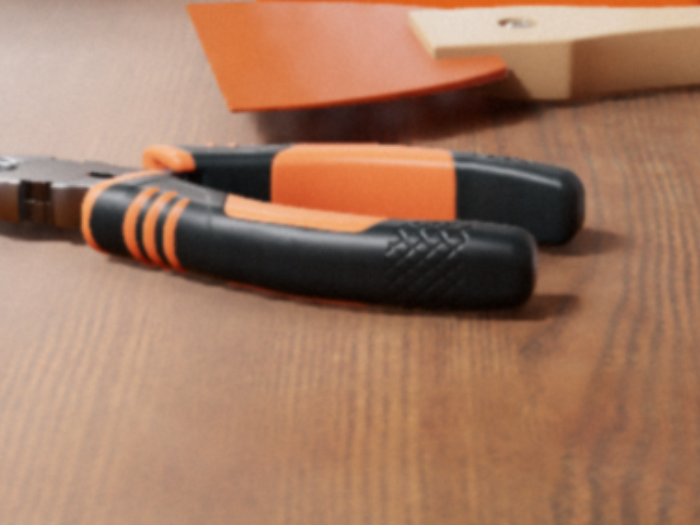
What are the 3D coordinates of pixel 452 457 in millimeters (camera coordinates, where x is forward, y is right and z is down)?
(467, 17, 32)

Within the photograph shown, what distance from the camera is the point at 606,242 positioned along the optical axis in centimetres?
57.4

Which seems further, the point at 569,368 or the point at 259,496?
the point at 569,368

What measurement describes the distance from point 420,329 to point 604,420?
0.055 metres

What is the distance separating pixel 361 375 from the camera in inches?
19.81

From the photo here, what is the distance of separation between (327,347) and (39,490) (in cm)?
8.0

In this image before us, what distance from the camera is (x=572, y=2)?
2.452ft

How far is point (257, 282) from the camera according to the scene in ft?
1.773

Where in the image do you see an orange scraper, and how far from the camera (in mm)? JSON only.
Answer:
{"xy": [507, 41], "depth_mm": 663}

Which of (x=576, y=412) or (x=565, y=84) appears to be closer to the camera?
(x=576, y=412)

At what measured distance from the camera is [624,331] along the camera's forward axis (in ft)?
1.720

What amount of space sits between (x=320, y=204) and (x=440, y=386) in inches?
3.54

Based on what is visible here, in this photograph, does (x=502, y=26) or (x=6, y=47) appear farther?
(x=6, y=47)

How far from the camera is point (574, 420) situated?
0.482m

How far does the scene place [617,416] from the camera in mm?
484

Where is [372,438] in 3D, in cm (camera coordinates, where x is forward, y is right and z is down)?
(47.5, 0.4, 3.0)

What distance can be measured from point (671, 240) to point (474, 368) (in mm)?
84

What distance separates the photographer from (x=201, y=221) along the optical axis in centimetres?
54.4
